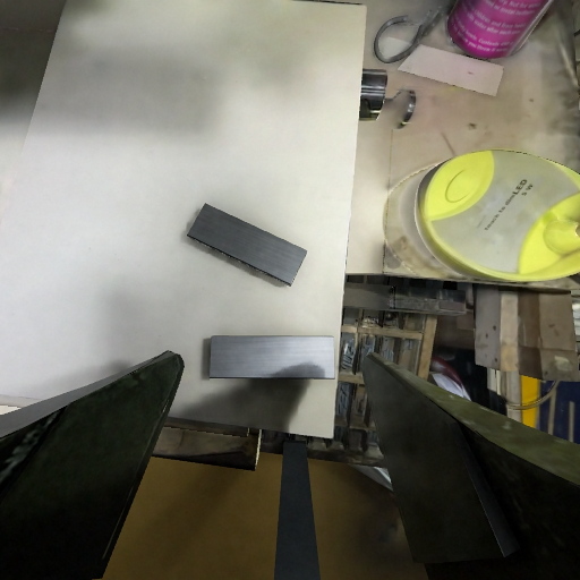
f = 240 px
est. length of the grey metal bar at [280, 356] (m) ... 0.069
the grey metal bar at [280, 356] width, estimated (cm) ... 2.3
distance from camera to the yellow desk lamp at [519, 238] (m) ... 0.239
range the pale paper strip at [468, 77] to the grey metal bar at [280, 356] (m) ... 0.409
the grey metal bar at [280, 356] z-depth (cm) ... 13.4
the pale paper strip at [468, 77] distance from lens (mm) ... 295
